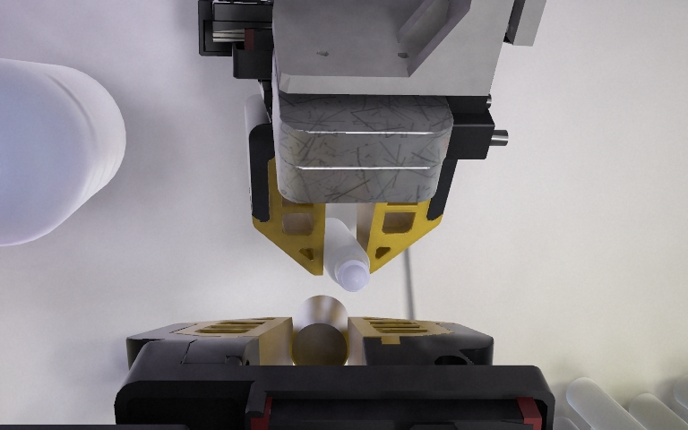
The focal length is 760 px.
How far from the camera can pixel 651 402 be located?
13.78 inches

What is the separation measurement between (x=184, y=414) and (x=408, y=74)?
9.5 centimetres

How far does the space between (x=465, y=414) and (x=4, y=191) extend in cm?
12.9

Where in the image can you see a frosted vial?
[342, 237]

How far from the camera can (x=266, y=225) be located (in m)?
0.266

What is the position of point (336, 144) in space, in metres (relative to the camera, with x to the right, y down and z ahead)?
(-0.002, -0.016, 0.177)

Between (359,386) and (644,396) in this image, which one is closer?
(359,386)

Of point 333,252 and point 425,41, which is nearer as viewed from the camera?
point 425,41

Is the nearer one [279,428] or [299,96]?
[279,428]

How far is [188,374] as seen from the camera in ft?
0.410

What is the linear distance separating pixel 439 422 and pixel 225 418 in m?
0.037

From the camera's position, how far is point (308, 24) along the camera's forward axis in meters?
0.194

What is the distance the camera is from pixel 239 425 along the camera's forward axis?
0.128 meters

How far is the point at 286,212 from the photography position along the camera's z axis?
26.3 cm

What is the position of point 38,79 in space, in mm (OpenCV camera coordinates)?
(-81, -36, 203)

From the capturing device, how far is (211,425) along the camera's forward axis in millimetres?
128

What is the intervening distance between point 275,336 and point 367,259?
9.9 centimetres

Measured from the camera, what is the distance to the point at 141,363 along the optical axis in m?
0.129
